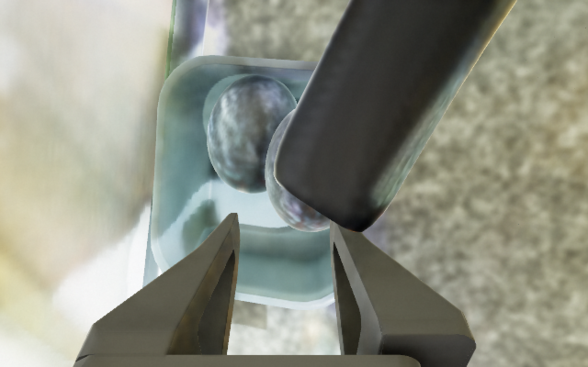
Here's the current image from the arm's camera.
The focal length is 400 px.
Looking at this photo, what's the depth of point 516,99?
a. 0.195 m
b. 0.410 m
a. 0.195 m
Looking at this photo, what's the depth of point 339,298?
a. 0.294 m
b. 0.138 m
b. 0.138 m
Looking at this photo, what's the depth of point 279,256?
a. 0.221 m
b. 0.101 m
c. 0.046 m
a. 0.221 m
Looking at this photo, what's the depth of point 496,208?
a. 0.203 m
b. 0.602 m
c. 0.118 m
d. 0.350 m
a. 0.203 m
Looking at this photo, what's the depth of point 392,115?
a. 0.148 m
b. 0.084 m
b. 0.084 m
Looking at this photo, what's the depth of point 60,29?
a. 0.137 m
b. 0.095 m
a. 0.137 m
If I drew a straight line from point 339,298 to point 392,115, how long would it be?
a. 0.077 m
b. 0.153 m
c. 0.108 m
a. 0.077 m
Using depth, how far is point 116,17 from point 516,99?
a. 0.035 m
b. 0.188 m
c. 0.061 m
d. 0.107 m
b. 0.188 m
